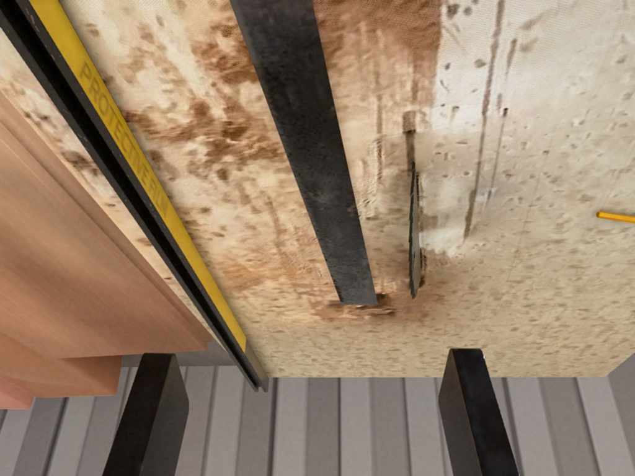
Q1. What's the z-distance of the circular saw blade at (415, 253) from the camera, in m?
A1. 0.57

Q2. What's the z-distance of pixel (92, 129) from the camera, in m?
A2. 0.43

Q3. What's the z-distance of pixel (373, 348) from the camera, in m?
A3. 0.94

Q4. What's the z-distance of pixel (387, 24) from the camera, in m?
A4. 0.35

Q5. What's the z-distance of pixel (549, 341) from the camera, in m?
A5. 0.88

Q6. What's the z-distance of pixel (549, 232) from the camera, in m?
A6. 0.58

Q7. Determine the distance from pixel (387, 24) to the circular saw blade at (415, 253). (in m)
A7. 0.27

